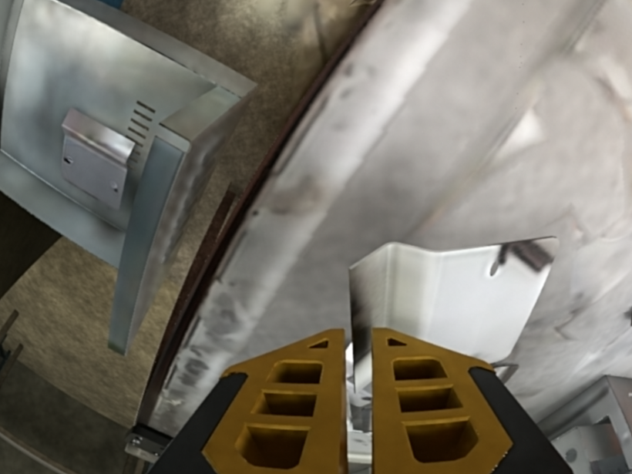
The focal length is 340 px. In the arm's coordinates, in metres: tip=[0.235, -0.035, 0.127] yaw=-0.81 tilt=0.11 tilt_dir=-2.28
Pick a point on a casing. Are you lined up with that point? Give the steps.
Casing: pixel (596, 407)
Spot straight below the gripper: (355, 234)
Gap right in the picture ≈ 0.208 m
Gap up in the picture ≈ -0.177 m
Picture right, in the arm's axes = (cos(yaw), sin(yaw)) = (cos(-0.81), sin(-0.81)) = (0.689, -0.724)
Picture up, in the arm's axes = (-sin(yaw), cos(yaw)) = (0.724, 0.689)
Move = gap right · picture right + gap up · picture up = 0.208 · (0.689, -0.724) + (-0.177) · (0.724, 0.689) = (0.015, -0.273) m
Target = tip + move = (0.235, -0.035) + (0.015, -0.273) = (0.250, -0.308) m
Distance to move = √(0.015² + (-0.273)²) = 0.273 m
Lined up (within 0.02 m)? 0.273 ≥ 0.02, so no
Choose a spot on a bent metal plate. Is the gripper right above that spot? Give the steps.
Bent metal plate: pixel (100, 161)
Spot straight below the gripper: (355, 234)
Gap right in the picture ≈ -0.174 m
Gap up in the picture ≈ 0.017 m
Picture right, in the arm's axes = (cos(yaw), sin(yaw)) = (cos(-0.81), sin(-0.81)) = (0.689, -0.724)
Picture up, in the arm's axes = (-sin(yaw), cos(yaw)) = (0.724, 0.689)
Move = gap right · picture right + gap up · picture up = -0.174 · (0.689, -0.724) + 0.017 · (0.724, 0.689) = (-0.108, 0.138) m
Target = tip + move = (0.235, -0.035) + (-0.108, 0.138) = (0.127, 0.103) m
Distance to move = √((-0.108)² + 0.138²) = 0.175 m
Lined up (within 0.02 m)? 0.175 ≥ 0.02, so no
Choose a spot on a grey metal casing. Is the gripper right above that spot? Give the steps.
Grey metal casing: pixel (95, 42)
Spot straight below the gripper: (355, 234)
Gap right in the picture ≈ -0.157 m
Gap up in the picture ≈ 0.097 m
Picture right, in the arm's axes = (cos(yaw), sin(yaw)) = (cos(-0.81), sin(-0.81)) = (0.689, -0.724)
Picture up, in the arm's axes = (-sin(yaw), cos(yaw)) = (0.724, 0.689)
Move = gap right · picture right + gap up · picture up = -0.157 · (0.689, -0.724) + 0.097 · (0.724, 0.689) = (-0.038, 0.181) m
Target = tip + move = (0.235, -0.035) + (-0.038, 0.181) = (0.197, 0.146) m
Distance to move = √((-0.038)² + 0.181²) = 0.185 m
Lined up (within 0.02 m)? 0.185 ≥ 0.02, so no
